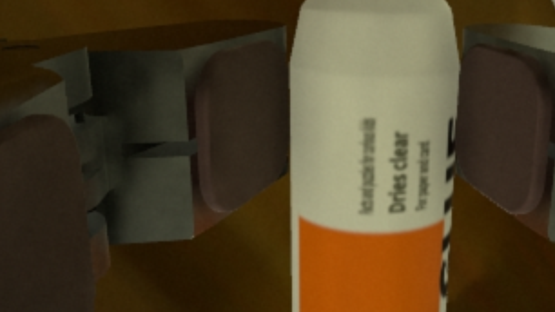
Find the depth of point (48, 207). Report lengths in m. Approximately 0.071 metres.
I want to know how far point (370, 113) is from the camera. Report lengths in m. Approximately 0.122 metres.
How much farther off is point (245, 213) than point (468, 82)? Report lengths in m. Close to 0.075 metres.
For the log: distance between point (214, 231) and point (474, 140)? Report lengths in m. 0.099 metres
Which is nearest the camera out of point (214, 231) and point (158, 151)? Point (158, 151), by the look of it.
What's the depth to point (474, 140)? Report lengths in m. Maybe 0.126 metres.
